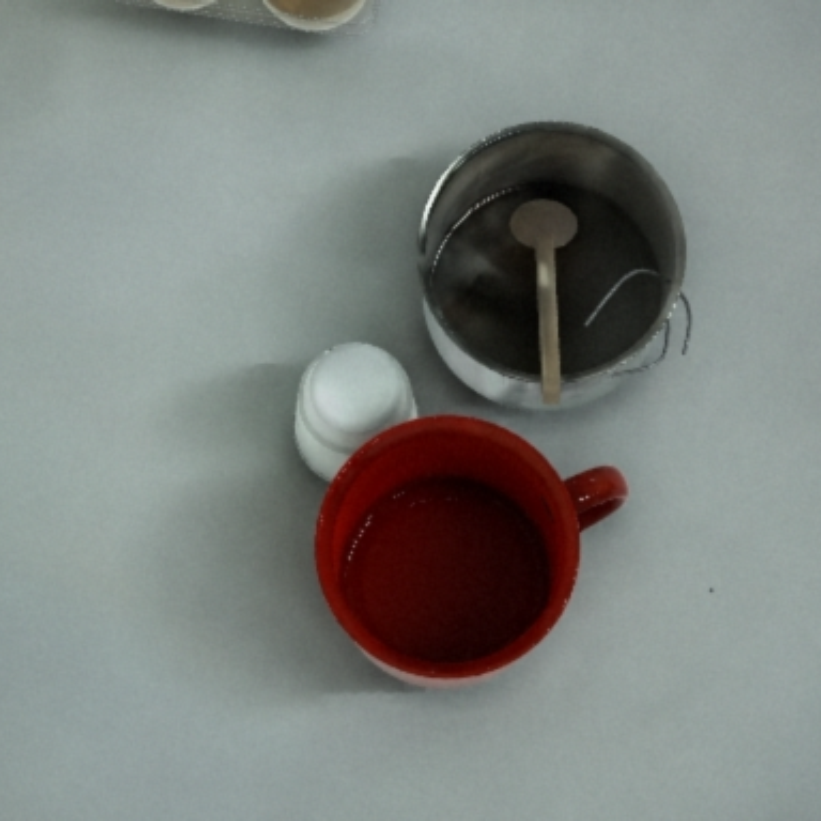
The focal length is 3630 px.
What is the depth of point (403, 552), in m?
1.321
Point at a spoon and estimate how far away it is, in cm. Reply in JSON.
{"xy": [552, 229], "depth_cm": 132.4}
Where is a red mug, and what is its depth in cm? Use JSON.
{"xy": [403, 522], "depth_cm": 132.3}
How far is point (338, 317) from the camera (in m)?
1.341
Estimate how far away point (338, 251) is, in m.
1.346
